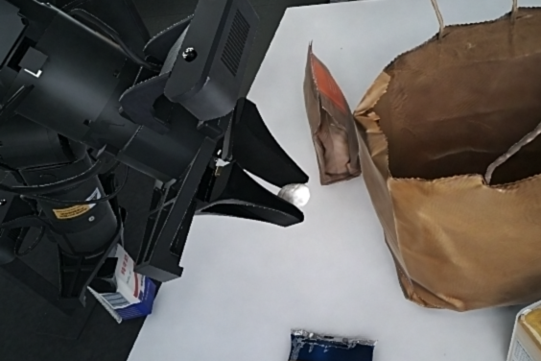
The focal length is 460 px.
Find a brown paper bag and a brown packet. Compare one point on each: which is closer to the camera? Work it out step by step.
Brown paper bag: at (532, 149), depth ≈ 54.4 cm
Brown packet: at (329, 148), depth ≈ 63.1 cm
Compare the depths: 54.4 < 63.1
Answer: brown paper bag
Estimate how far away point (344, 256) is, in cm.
59.0
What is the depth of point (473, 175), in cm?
32.1
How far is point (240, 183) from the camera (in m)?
0.269
